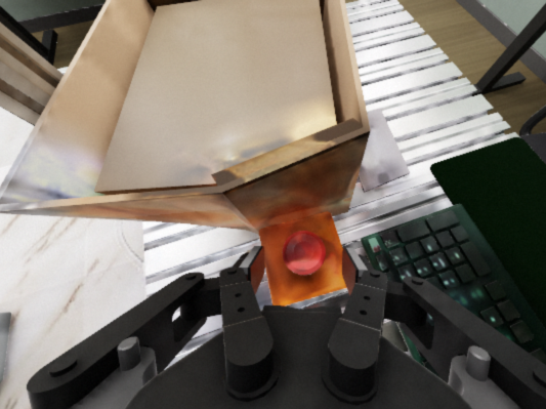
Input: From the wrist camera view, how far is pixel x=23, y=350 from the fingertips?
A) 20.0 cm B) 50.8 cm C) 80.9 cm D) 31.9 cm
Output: D) 31.9 cm
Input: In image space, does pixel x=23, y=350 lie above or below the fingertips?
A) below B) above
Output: A) below
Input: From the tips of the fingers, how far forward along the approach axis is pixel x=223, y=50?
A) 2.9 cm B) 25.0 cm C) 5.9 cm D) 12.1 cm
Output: C) 5.9 cm
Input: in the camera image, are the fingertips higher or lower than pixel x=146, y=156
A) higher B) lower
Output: B) lower
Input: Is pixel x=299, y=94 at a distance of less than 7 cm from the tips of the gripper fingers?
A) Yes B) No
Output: B) No
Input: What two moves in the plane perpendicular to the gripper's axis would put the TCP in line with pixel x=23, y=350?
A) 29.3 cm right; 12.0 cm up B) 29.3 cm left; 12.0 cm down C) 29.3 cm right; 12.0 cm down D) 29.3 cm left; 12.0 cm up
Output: B) 29.3 cm left; 12.0 cm down
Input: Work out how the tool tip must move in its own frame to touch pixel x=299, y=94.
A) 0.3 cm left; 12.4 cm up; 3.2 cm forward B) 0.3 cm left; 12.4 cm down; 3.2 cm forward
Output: A) 0.3 cm left; 12.4 cm up; 3.2 cm forward
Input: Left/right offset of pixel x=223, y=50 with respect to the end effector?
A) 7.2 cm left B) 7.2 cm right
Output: A) 7.2 cm left
